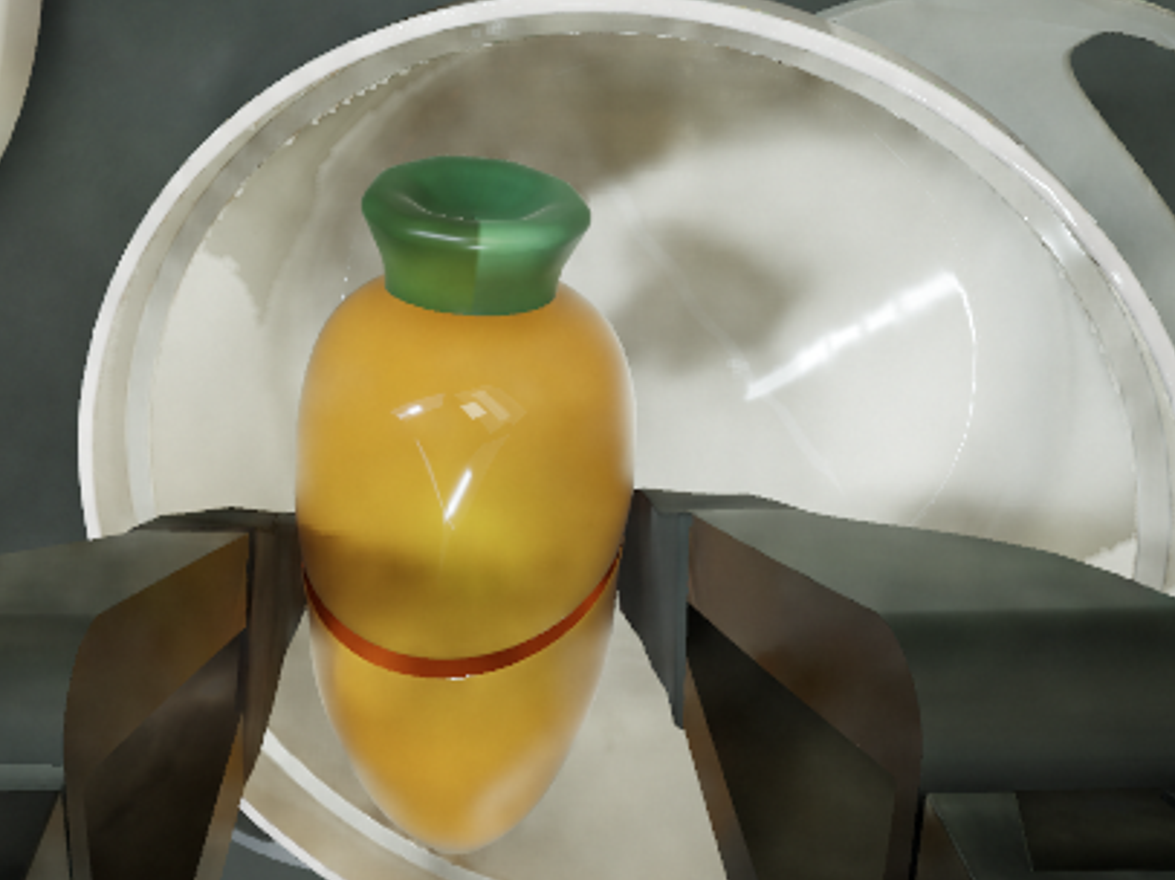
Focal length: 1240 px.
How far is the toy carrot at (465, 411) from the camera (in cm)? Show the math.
Real size: about 5.0 cm
Edges: (465, 156), (465, 657)
Size in the image = 657 - 156 = 501 px
Distance = focal length * real size / size in the image = 1240 * 5.0 / 501 = 12.4 cm
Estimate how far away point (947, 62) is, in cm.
11.0
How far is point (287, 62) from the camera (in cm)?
17.8
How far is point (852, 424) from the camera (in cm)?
17.3
